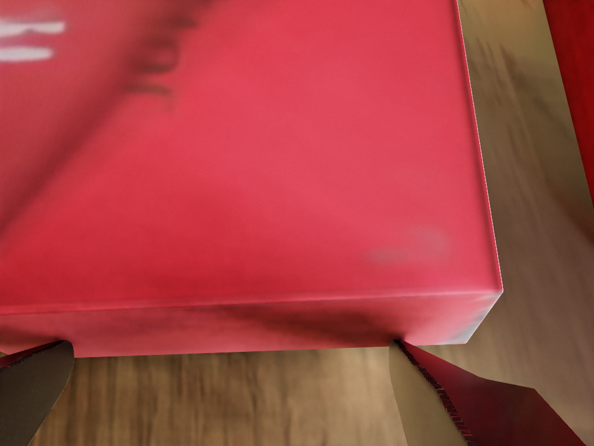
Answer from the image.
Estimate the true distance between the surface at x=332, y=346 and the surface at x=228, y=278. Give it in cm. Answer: 3.5
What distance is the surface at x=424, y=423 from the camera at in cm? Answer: 7.6
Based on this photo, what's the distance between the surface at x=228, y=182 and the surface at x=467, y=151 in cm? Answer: 3.8
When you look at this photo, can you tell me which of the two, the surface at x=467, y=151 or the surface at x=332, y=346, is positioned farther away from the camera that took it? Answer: surface at x=332, y=346
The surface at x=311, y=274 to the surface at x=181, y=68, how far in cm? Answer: 4.7
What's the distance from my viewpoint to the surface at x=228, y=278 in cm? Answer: 8.1
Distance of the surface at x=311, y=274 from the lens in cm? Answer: 7.9
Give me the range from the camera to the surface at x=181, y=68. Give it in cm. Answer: 9.9
